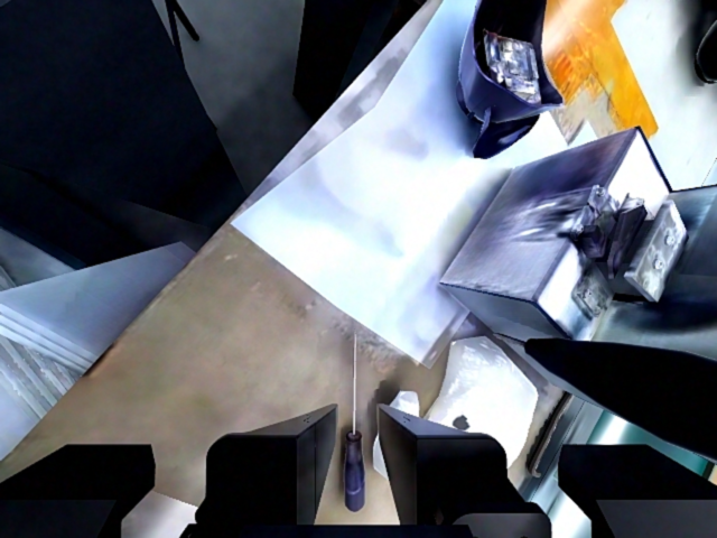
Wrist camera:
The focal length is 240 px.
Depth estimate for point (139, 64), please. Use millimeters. 183 mm
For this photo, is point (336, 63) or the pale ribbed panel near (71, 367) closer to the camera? The pale ribbed panel near (71, 367)
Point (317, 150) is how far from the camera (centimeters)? 16.2 cm
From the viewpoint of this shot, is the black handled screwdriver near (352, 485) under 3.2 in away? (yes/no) No
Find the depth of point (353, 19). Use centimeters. 49.1 cm
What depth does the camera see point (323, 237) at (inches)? 6.6 in
